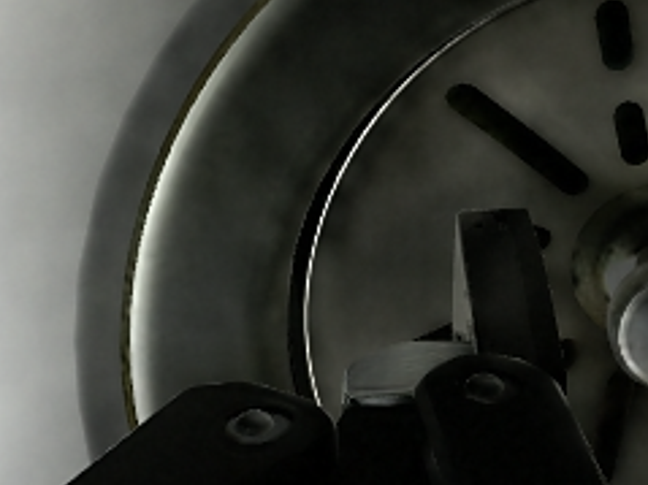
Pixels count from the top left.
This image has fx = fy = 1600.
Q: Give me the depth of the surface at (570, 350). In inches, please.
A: Approx. 7.6in.
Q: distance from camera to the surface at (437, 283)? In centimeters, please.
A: Approx. 18.5cm.
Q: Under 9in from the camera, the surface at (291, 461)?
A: Yes.
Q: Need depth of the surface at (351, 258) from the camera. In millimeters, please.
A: Approx. 177mm.
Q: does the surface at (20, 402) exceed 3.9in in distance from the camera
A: Yes.
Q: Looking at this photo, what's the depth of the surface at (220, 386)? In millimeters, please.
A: Approx. 127mm.
